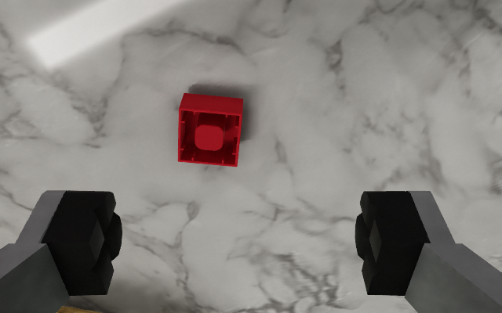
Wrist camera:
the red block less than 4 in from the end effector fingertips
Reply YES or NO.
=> NO
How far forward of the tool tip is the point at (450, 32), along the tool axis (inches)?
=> ~5.4 in
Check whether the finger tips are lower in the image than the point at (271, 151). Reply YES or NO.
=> YES
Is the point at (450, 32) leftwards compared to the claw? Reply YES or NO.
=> NO
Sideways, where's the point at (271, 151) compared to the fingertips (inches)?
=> Right by 0.6 in
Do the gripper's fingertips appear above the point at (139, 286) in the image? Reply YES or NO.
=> YES
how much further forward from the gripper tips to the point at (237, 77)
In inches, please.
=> ~5.3 in
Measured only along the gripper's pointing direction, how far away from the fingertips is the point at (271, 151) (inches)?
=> ~5.1 in
